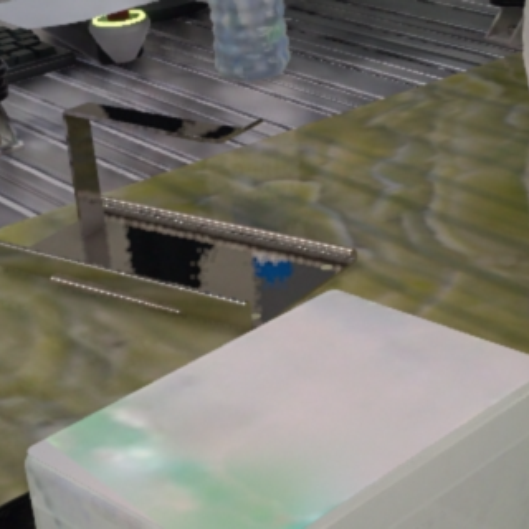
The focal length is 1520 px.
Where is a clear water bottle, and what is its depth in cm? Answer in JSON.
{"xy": [262, 25], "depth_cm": 113.8}
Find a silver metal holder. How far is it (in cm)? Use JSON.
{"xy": [139, 242], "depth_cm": 89.1}
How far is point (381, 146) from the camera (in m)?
1.00
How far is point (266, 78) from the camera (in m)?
1.17
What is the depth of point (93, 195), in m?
0.91
